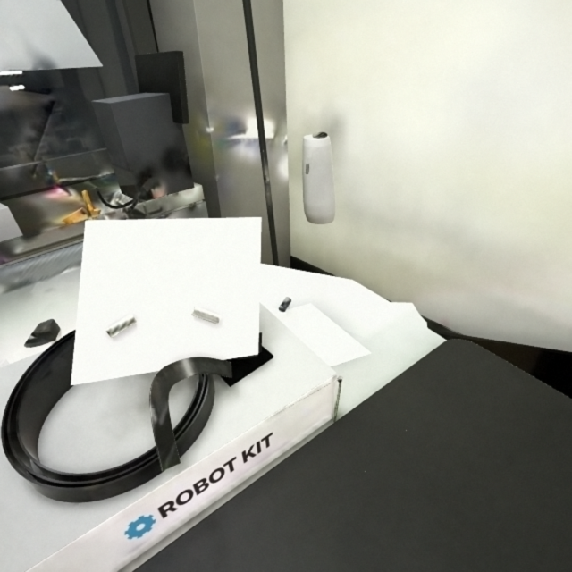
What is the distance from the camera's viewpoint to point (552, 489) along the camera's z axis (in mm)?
426

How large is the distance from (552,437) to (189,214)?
1.36 metres

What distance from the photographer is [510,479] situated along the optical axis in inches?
17.21

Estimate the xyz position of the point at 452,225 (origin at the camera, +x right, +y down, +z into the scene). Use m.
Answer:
(0.699, -0.253, 1.383)

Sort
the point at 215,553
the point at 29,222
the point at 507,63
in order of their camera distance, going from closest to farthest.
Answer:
the point at 215,553 < the point at 507,63 < the point at 29,222

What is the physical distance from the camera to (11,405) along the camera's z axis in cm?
39.9

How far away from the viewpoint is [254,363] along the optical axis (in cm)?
49.7

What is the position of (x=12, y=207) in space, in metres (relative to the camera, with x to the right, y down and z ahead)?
(-1.055, -0.301, 1.270)

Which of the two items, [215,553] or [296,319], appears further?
[296,319]

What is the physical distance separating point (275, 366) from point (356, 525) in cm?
21.9

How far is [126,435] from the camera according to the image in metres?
0.41

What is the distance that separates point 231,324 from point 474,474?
386 mm

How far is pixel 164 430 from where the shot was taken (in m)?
0.34

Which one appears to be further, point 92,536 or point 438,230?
point 438,230

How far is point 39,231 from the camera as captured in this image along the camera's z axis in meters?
1.08

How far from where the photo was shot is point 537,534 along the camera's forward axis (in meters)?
0.39

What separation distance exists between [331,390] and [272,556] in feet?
0.69
